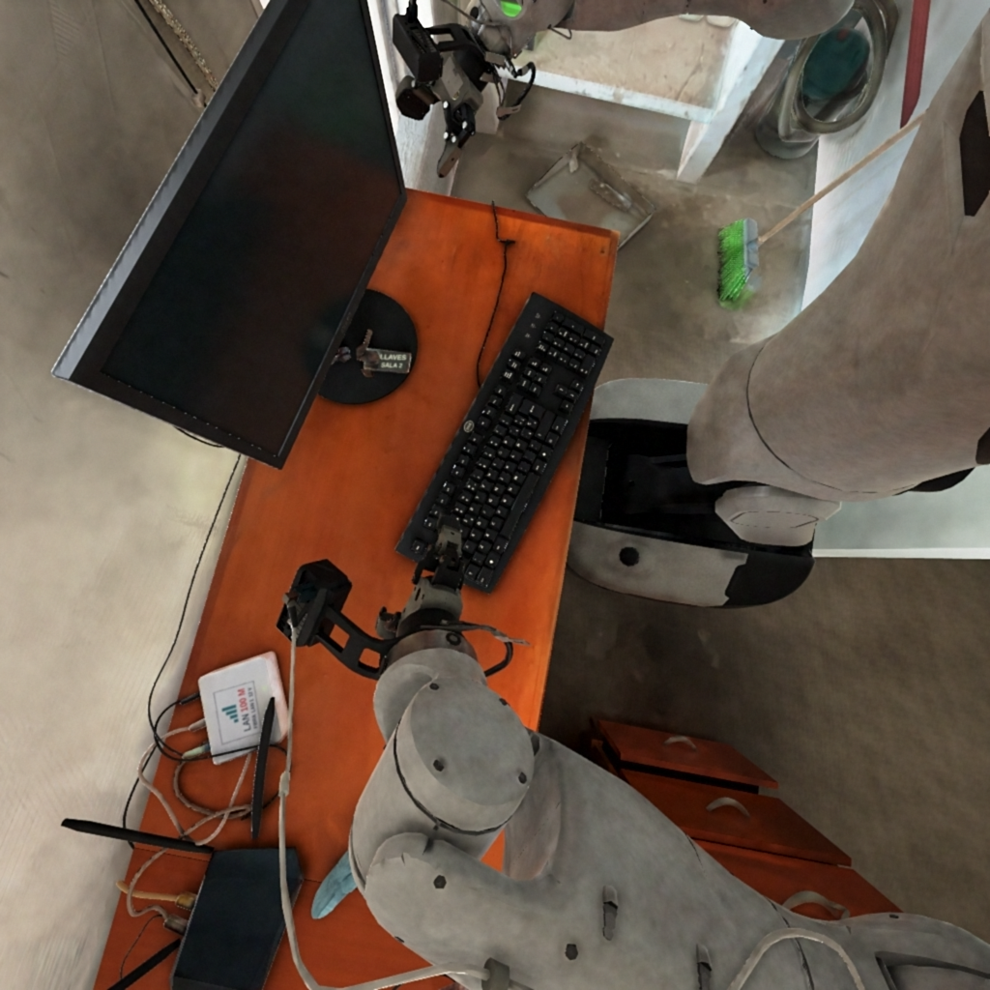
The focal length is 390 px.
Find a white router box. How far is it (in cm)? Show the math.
Location: (235, 723)
Opposite edges: (223, 667), (237, 749)
Size in pixels = sqrt((237 - 223)**2 + (749 - 667)**2) = 83 px
Physical size ~ 10.8 cm
Depth = focal length * physical size / size in pixels = 390 * 10.8 / 83 = 50.7 cm
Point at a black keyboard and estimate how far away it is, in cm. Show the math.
Location: (520, 418)
Opposite edges: (463, 420), (555, 469)
Size in pixels = sqrt((555 - 463)**2 + (469 - 420)**2) = 104 px
Physical size ~ 16.1 cm
Depth = focal length * physical size / size in pixels = 390 * 16.1 / 104 = 60.4 cm
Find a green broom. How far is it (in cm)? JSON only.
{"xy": [739, 256], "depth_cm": 143.1}
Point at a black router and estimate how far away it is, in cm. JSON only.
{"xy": [243, 932], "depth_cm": 48.9}
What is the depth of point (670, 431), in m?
1.044
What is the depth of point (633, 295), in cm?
148.4
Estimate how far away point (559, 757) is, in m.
0.241
